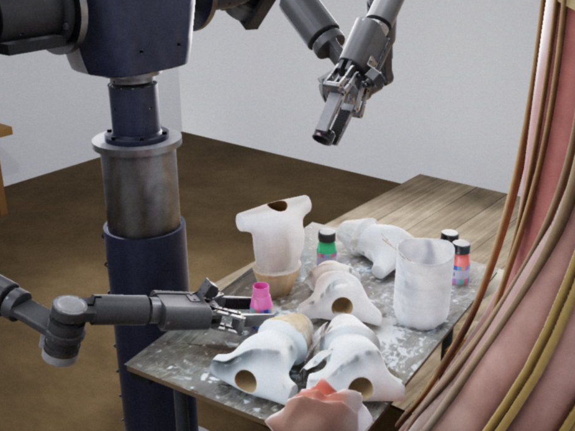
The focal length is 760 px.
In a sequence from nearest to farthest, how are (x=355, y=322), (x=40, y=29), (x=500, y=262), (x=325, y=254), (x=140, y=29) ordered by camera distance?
(x=355, y=322) → (x=40, y=29) → (x=140, y=29) → (x=325, y=254) → (x=500, y=262)

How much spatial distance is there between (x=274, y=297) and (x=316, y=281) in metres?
0.089

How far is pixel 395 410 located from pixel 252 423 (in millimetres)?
542

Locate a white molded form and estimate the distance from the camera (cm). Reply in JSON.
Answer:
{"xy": [272, 231], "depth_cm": 135.9}

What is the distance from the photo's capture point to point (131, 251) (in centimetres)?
159.6

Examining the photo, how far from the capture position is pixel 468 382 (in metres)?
0.754

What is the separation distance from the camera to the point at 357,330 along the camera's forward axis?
118.7cm

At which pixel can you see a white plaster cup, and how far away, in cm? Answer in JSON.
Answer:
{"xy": [429, 281], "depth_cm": 127.8}

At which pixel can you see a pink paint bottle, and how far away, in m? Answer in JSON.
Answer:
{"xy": [261, 303], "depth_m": 1.310}

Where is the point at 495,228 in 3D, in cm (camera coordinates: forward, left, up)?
(291.0, -79.4, -4.9)

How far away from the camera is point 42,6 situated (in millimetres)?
1289

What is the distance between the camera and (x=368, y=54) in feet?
4.122

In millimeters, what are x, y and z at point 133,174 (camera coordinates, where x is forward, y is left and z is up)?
(1541, 314, 83)

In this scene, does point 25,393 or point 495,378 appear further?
point 25,393

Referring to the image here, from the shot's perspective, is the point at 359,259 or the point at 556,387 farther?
the point at 359,259

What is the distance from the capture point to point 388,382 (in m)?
1.114

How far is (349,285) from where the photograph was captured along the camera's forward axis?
1320 millimetres

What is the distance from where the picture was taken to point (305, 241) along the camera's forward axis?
5.514 ft

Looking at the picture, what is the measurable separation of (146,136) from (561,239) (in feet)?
3.407

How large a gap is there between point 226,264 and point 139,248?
167.8cm
